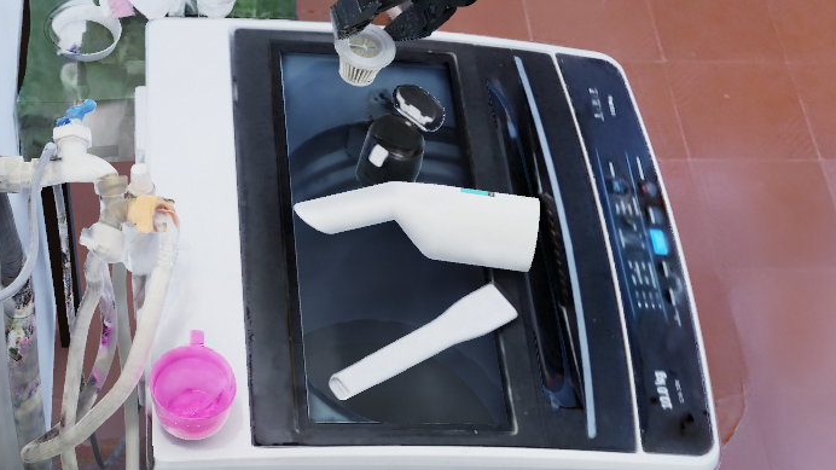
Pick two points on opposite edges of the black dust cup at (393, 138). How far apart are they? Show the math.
Physical span ≈ 6.4 cm
Endpoints: (369, 127), (423, 152)
Span in pixels = √((423 − 369)² + (152 − 127)²) = 60 px
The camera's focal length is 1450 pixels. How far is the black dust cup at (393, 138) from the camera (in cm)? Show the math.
Depth = focal length × physical span ÷ span in pixels = 1450 × 6.4 ÷ 60 = 154.7 cm
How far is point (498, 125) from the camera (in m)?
1.649
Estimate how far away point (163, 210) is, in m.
1.343
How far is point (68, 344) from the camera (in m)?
2.529
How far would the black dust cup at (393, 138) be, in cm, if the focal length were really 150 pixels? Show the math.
Depth = focal length × physical span ÷ span in pixels = 150 × 6.4 ÷ 60 = 16.0 cm
